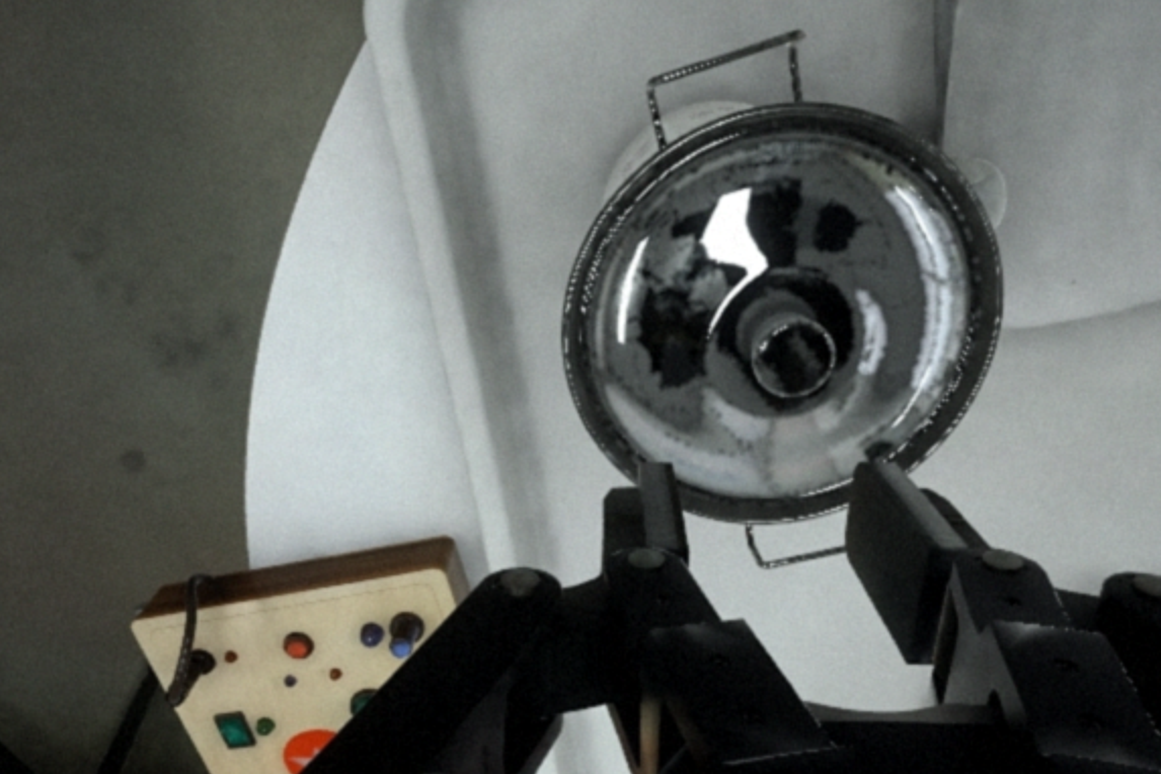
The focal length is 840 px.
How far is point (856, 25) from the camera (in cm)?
28.5
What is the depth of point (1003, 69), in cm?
26.9
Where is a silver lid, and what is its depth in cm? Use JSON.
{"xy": [700, 288], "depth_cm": 18.5}
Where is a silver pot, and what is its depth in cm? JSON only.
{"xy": [813, 108], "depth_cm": 17.2}
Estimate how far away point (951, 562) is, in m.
0.130
